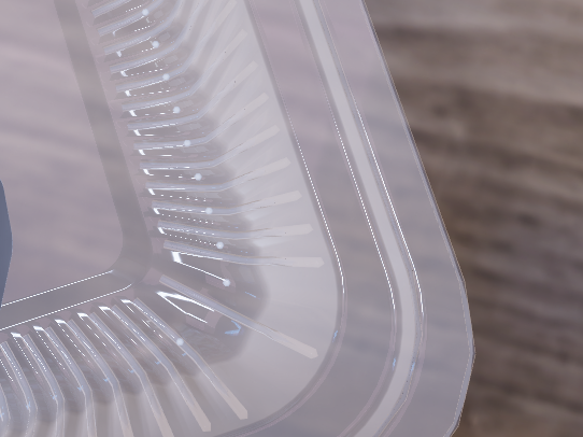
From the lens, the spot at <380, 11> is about 14.0 centimeters away.
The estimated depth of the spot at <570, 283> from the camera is 13.7 centimeters.
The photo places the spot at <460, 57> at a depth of 14.0 centimeters.
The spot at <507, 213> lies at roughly 13.8 centimeters from the camera.
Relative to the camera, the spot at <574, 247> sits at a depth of 13.8 centimeters.
